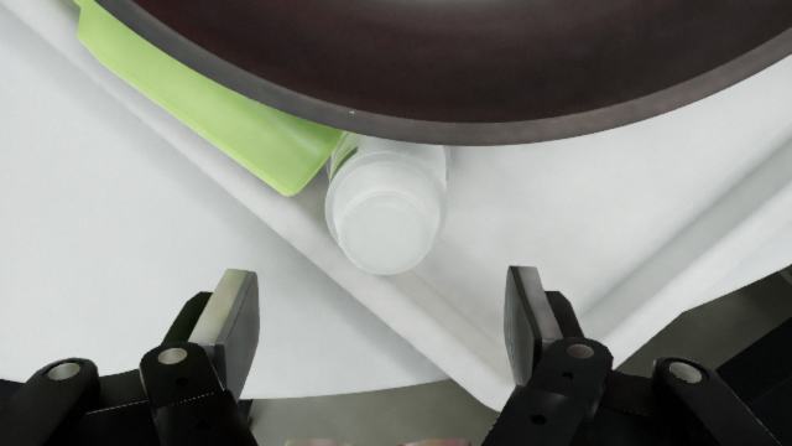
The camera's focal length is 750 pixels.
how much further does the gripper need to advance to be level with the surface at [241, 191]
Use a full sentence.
Only counting the approach direction, the surface at [241, 191] is forward of the fingertip plane by 7.5 cm.

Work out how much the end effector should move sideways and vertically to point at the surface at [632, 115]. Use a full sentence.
Aligning the claw with the surface at [632, 115] in the gripper's own frame takes 7.2 cm right and 3.4 cm up.

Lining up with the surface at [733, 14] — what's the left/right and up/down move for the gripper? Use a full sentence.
The planar move that aligns the end effector with the surface at [733, 14] is 10.5 cm right and 6.0 cm up.

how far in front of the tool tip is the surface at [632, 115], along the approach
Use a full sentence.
The forward distance from the fingertips along the gripper's pointing direction to the surface at [632, 115] is 4.2 cm.

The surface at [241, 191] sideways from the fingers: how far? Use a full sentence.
Laterally, the surface at [241, 191] lies away from the gripper tips by 5.0 cm left.

